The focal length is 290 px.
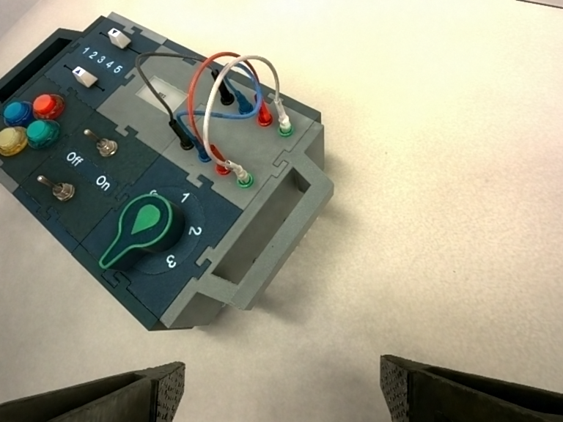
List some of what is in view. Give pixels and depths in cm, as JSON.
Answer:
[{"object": "dark gray cable", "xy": [201, 60], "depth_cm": 23.7}, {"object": "red cable", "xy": [199, 139], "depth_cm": 19.8}, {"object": "white plug", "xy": [283, 119], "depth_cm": 23.0}, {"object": "white cable", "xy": [221, 75], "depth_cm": 16.2}, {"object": "blue cable", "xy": [256, 82], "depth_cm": 20.2}]

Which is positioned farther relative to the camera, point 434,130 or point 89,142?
point 434,130

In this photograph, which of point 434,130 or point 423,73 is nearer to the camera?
point 434,130

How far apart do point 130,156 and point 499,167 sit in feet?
1.21

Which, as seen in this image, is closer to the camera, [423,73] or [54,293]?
[54,293]

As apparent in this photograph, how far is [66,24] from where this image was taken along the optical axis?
49.2 centimetres

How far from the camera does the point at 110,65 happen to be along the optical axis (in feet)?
1.02

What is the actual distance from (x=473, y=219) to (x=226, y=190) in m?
0.24

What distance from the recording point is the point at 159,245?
0.697 feet

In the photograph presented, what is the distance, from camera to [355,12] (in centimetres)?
40.6

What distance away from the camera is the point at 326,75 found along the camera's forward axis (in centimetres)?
37.4

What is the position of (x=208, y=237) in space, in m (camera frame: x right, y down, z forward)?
(-0.057, 0.020, 0.224)

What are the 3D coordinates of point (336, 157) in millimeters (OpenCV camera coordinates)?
(63, -62, 330)

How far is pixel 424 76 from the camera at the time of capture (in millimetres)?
352

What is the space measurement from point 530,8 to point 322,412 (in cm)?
53.0

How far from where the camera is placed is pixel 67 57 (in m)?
0.33

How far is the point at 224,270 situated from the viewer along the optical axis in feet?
0.76

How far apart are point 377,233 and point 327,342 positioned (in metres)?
0.12
